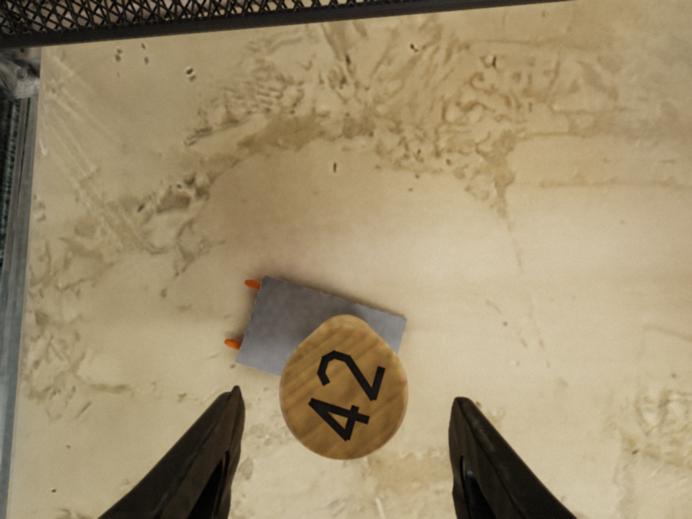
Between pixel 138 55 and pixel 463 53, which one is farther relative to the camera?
pixel 138 55

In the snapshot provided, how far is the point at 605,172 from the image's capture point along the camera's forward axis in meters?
0.174

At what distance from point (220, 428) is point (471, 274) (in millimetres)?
128

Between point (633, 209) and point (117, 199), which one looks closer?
point (633, 209)

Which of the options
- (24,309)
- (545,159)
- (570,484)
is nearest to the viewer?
(570,484)

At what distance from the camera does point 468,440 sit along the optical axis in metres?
0.085

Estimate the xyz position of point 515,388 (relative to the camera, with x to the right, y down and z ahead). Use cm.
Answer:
(7.6, 5.7, 16.4)

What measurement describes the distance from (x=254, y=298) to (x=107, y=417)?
0.310ft

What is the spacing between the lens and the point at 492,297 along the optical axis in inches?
6.72

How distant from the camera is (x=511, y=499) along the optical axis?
2.54 inches

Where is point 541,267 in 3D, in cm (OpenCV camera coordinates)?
(9.0, 0.4, 17.0)

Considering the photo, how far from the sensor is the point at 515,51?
0.615ft

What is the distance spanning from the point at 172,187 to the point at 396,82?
131mm

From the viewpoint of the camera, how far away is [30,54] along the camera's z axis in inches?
9.79

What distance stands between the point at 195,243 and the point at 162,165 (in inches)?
1.93

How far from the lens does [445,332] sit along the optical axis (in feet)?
0.560

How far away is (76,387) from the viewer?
0.617ft
